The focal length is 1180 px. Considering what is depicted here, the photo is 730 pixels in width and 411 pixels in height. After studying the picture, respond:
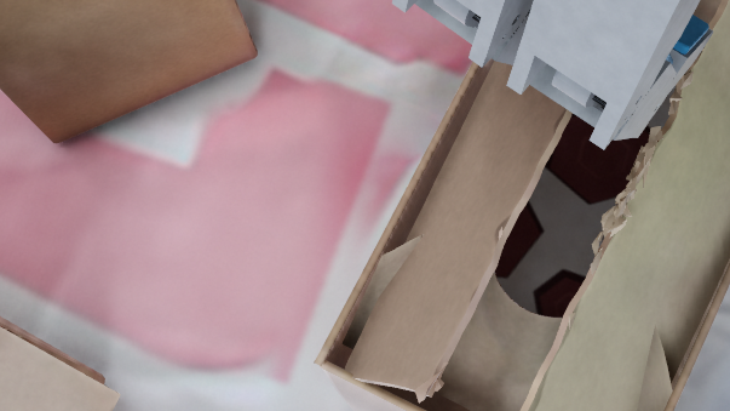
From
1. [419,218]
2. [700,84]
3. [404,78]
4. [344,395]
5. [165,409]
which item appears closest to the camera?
[700,84]

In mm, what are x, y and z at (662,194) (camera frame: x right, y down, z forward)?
(93, -3, 371)

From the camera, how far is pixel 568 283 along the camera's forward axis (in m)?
0.451

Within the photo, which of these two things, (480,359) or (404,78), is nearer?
(480,359)

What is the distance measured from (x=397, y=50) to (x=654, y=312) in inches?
9.52

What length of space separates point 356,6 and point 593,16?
36.6 centimetres

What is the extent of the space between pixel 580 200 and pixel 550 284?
3.5 cm

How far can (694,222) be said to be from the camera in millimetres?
382

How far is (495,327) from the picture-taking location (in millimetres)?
389

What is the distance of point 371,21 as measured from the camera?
0.583 metres

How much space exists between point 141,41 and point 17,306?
0.465 feet

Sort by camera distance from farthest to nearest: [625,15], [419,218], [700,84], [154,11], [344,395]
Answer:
[154,11] → [344,395] → [419,218] → [700,84] → [625,15]

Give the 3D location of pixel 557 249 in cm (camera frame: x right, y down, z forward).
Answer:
(7.4, 1.7, 45.4)

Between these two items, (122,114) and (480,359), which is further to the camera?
(122,114)

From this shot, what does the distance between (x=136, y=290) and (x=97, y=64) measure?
10.8cm

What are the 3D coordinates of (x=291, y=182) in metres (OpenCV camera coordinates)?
(-0.035, -0.011, 0.563)

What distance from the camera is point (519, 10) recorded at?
26.2cm

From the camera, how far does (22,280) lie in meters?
0.559

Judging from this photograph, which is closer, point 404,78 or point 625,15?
point 625,15

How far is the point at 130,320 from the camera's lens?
549mm

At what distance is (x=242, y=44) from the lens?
56.1 cm

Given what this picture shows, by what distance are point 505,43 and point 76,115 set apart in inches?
13.01

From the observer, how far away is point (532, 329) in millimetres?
386
